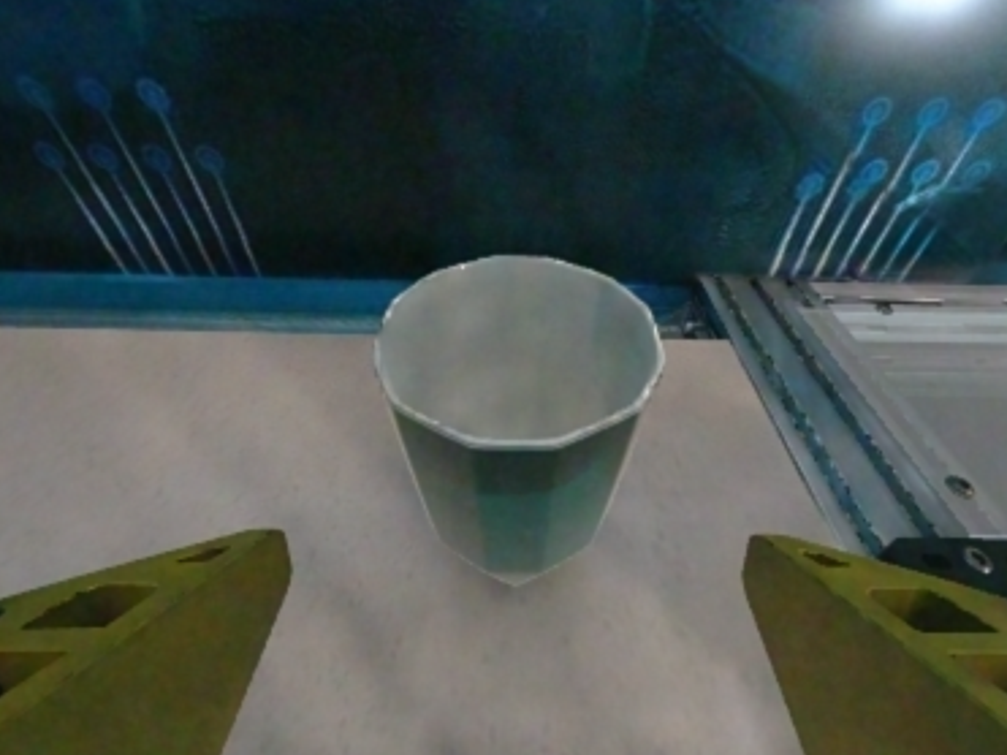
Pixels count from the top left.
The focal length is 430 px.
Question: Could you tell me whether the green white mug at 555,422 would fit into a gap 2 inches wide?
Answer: Nope.

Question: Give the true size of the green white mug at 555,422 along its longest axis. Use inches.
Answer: 4.3 inches.

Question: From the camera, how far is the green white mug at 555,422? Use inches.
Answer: 8.1 inches.

